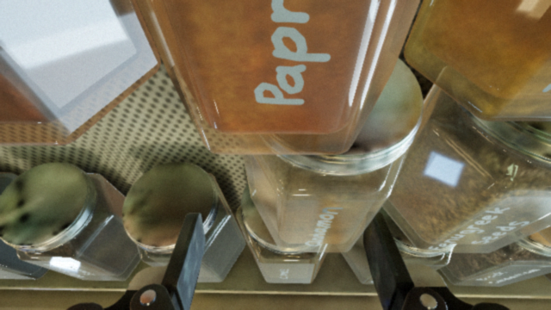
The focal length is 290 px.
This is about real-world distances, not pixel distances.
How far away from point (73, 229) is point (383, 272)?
0.624 feet

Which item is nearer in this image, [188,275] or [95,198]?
[188,275]

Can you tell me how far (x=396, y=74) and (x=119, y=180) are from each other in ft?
0.753

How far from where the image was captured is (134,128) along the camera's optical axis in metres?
0.183

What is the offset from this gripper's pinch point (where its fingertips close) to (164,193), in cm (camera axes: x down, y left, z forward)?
(-0.3, 7.9, 4.8)

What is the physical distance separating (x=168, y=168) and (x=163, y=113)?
0.050 meters

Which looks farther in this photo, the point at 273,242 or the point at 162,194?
the point at 162,194

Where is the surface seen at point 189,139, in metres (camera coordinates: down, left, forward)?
(-0.010, 0.058, 0.192)

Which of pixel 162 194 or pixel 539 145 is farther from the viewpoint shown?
pixel 162 194

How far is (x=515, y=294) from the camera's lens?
0.240 meters

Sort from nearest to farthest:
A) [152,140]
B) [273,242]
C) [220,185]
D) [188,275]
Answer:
1. [188,275]
2. [273,242]
3. [152,140]
4. [220,185]

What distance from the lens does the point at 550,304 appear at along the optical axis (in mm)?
249

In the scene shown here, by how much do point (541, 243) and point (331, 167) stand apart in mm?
161

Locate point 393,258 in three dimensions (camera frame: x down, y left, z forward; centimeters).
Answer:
(4.0, -4.5, 10.9)

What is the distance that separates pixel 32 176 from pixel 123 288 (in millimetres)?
121

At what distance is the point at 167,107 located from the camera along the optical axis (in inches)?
6.54

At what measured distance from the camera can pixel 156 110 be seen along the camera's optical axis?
16.9 centimetres

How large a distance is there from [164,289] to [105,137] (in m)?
0.135

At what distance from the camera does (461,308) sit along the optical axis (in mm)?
95

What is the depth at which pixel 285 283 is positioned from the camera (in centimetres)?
25.2

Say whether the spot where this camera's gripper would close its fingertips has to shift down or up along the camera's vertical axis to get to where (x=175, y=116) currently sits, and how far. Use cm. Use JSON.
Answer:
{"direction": "up", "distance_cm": 5.2}

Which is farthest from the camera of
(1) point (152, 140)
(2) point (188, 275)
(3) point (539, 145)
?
(1) point (152, 140)

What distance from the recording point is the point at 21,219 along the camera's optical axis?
0.188 meters

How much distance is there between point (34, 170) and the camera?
207 millimetres

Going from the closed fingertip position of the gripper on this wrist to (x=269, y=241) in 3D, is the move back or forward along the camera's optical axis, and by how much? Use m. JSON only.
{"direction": "forward", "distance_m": 0.026}

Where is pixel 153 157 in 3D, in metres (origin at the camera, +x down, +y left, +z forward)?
(0.002, 0.090, 0.211)

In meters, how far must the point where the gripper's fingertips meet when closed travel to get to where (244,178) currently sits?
0.095
